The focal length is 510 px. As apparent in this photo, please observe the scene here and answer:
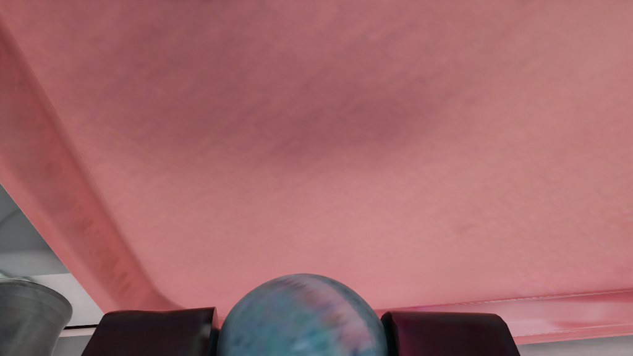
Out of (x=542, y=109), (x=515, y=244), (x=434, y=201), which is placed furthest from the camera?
(x=515, y=244)

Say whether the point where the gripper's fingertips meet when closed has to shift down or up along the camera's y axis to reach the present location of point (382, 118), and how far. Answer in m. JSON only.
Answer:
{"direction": "up", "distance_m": 0.055}

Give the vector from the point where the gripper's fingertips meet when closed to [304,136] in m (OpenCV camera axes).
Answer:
(-0.001, -0.050, 0.035)

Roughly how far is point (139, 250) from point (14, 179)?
0.062 m

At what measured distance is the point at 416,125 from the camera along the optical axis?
0.527 feet

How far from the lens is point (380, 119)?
158 millimetres

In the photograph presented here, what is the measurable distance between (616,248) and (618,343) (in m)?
0.066

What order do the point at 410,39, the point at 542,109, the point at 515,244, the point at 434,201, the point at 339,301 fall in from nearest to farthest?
1. the point at 339,301
2. the point at 410,39
3. the point at 542,109
4. the point at 434,201
5. the point at 515,244

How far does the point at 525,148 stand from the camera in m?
0.170

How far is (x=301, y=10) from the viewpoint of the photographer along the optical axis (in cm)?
13.1

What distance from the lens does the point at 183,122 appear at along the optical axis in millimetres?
155

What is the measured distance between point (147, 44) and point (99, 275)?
0.317 ft

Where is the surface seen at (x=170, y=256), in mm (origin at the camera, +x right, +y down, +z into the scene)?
(-59, 32, 205)

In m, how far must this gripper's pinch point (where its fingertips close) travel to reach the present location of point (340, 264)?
0.089

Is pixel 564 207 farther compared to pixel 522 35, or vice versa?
pixel 564 207

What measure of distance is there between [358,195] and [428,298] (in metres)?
0.083

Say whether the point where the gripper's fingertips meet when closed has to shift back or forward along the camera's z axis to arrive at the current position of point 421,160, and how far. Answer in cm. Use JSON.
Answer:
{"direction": "forward", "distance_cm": 4.5}

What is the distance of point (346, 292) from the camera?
0.116 m

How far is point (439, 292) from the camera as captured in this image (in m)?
0.235

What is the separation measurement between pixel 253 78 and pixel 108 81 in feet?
0.134

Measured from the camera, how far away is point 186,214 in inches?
7.35

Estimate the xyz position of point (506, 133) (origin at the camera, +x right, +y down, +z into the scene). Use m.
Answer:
(0.062, -0.015, 0.165)

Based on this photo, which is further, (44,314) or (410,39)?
(44,314)

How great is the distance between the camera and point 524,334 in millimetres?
239

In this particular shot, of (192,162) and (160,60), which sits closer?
(160,60)

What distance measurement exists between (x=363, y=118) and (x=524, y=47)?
5.0 centimetres

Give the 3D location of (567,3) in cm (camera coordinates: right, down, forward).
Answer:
(6.6, -4.6, 13.3)
